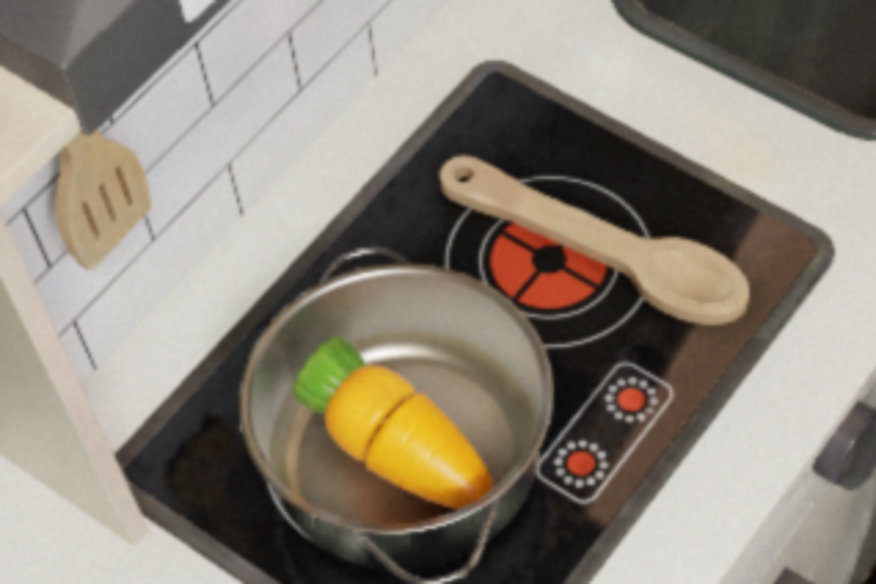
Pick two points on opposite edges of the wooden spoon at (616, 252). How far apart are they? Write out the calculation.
Actual span ≈ 14.5 cm
Opposite edges: (440, 186), (746, 302)
Span in pixels = √((746 − 440)² + (302 − 186)²) = 327 px
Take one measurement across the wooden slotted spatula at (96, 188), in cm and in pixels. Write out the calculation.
Actual span ≈ 4.0 cm
Opposite edges: (58, 231), (131, 151)
Span in pixels = √((131 − 58)² + (231 − 151)²) = 108 px
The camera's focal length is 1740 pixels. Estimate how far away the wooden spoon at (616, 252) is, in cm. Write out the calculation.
Depth = focal length × actual span ÷ span in pixels = 1740 × 14.5 ÷ 327 = 77.2 cm
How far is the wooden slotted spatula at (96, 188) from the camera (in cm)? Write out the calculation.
Depth = focal length × actual span ÷ span in pixels = 1740 × 4.0 ÷ 108 = 64.4 cm
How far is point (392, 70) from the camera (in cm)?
81.6
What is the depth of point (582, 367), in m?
0.729
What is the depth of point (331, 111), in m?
0.797
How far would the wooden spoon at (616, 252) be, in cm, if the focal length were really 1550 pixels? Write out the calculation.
Depth = focal length × actual span ÷ span in pixels = 1550 × 14.5 ÷ 327 = 68.7 cm
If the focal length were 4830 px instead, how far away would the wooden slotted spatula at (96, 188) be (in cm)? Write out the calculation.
Depth = focal length × actual span ÷ span in pixels = 4830 × 4.0 ÷ 108 = 178.9 cm
